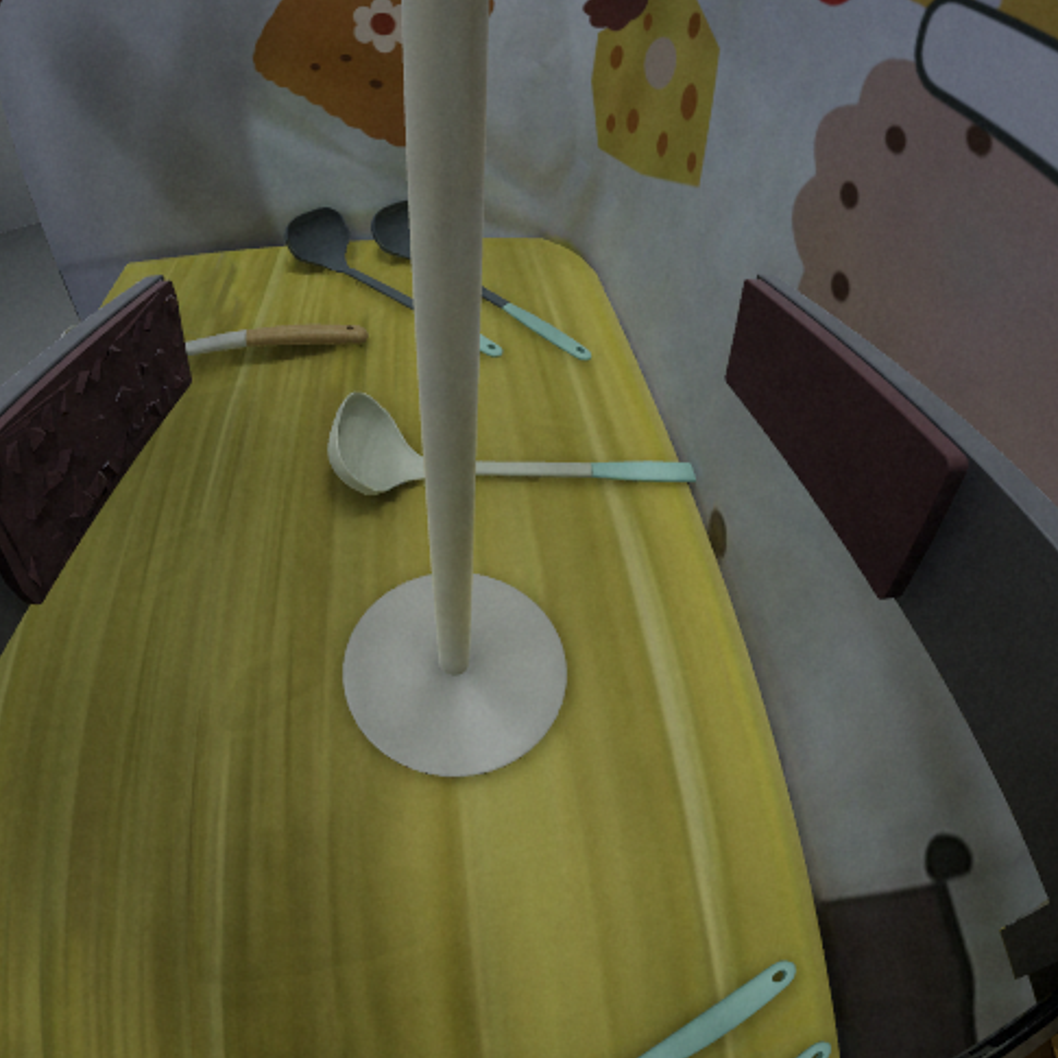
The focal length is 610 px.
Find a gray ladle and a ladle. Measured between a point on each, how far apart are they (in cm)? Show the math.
Gray ladle: at (319, 247), depth ~ 70.6 cm
Ladle: at (382, 459), depth ~ 48.2 cm
Difference in the image plane ~ 27.9 cm
Depth difference = 70.6 - 48.2 = 22.4 cm
Total distance = sqrt(difference in the image plane**2 + depth difference**2) = sqrt(27.9**2 + 22.4**2) = 35.8 cm
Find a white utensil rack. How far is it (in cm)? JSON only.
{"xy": [461, 686], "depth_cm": 34.7}
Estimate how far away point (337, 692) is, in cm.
35.5
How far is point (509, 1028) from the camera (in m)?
0.21
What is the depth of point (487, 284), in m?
0.67
